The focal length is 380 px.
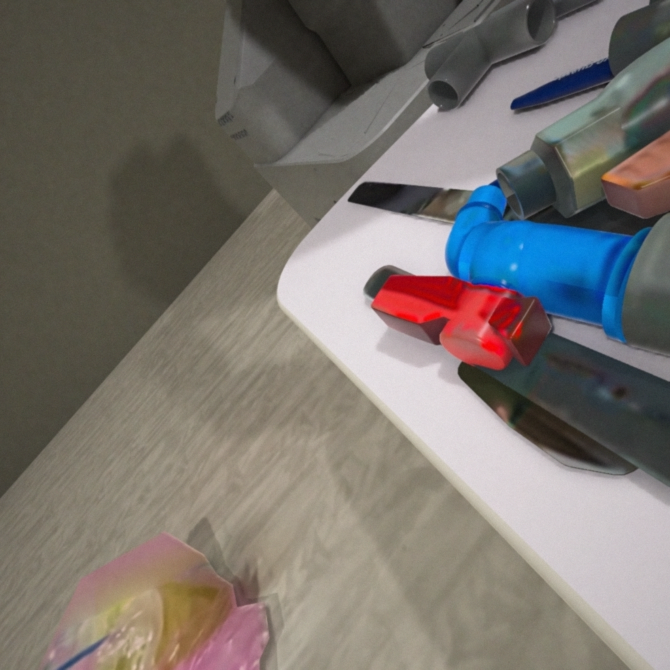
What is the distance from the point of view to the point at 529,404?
0.11 meters

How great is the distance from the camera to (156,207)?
4.787ft

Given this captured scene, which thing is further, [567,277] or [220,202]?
[220,202]

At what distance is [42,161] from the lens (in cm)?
127.6

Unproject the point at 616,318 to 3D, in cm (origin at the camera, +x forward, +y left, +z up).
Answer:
(9.4, -6.9, 0.4)

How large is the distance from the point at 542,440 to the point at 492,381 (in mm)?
25

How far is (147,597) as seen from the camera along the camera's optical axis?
45.7cm

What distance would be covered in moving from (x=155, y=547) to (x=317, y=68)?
0.73 metres

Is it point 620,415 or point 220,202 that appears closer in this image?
point 620,415

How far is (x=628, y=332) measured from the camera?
0.300 feet

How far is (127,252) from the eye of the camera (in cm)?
147.1

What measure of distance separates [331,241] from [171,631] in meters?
0.47

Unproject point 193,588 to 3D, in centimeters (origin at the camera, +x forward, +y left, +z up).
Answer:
(47.5, 17.5, -31.4)

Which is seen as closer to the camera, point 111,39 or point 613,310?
point 613,310

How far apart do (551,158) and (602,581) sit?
11.7cm

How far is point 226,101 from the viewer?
24.48 inches

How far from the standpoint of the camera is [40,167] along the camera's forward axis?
50.37 inches
